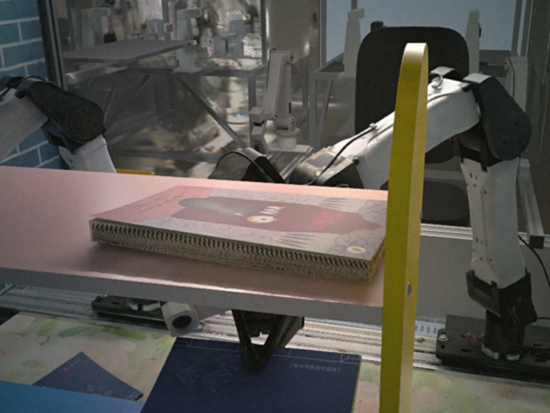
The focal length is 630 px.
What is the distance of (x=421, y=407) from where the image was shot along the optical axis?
889mm

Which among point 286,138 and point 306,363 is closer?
point 306,363

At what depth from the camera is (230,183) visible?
0.566 meters

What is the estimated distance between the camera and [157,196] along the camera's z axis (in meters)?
0.514

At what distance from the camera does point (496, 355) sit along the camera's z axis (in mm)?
944

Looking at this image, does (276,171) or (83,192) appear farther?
(276,171)

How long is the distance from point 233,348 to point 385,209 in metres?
0.226

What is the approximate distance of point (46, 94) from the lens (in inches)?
34.41

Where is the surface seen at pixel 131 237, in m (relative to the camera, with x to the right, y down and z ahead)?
(-0.097, 0.021, 0.432)

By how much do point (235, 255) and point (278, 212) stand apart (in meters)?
0.072

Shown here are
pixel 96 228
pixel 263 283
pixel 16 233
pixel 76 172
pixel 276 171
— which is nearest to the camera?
pixel 263 283

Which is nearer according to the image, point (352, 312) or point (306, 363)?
point (352, 312)

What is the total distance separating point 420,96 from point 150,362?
77.5cm

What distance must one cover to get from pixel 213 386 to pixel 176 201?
0.610 feet

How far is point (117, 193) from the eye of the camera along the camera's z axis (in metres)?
0.546

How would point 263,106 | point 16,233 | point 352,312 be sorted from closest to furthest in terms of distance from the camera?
point 352,312, point 16,233, point 263,106

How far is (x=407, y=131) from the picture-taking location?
336 mm

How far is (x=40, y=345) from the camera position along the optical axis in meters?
1.070

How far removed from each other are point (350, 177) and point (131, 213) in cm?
30.9

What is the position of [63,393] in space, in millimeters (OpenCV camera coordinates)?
(-237, 209, 716)

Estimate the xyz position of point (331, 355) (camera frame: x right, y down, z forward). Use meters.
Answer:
(0.053, 0.137, 0.580)

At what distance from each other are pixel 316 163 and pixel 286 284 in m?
0.359

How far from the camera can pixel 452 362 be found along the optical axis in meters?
0.975
